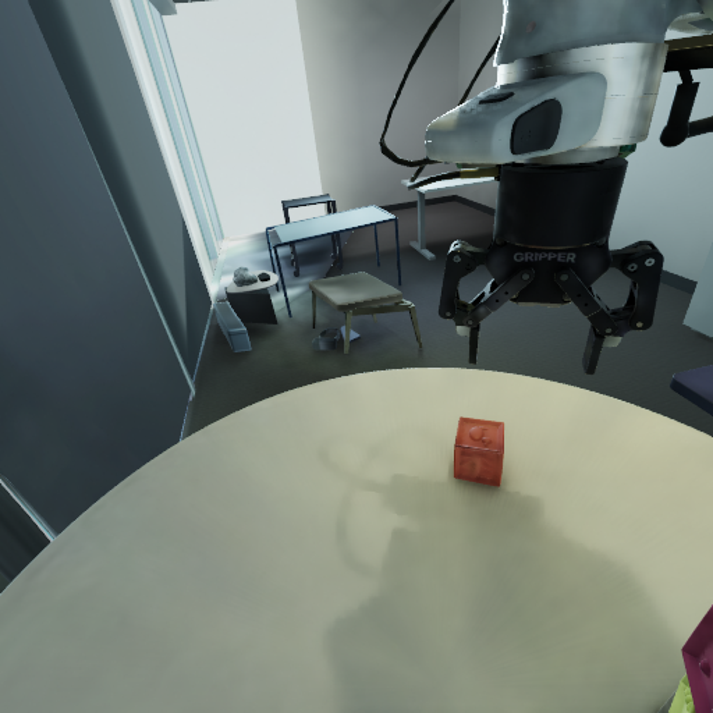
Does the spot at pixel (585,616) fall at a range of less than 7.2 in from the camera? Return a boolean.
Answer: False
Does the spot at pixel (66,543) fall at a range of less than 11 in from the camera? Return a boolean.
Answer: False
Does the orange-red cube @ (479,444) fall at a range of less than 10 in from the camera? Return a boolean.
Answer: False
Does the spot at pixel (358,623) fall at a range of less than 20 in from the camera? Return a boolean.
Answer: True
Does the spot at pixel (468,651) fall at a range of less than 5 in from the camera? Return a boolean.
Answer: False
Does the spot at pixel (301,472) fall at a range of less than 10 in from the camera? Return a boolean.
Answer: False
